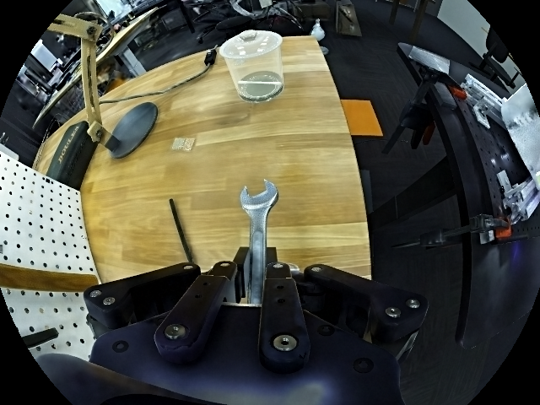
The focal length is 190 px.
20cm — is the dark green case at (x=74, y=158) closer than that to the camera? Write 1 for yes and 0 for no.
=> 0
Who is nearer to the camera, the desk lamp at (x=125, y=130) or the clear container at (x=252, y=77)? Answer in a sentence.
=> The nearer one is the clear container.
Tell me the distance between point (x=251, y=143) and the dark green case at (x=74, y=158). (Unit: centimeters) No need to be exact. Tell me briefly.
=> Around 44cm.
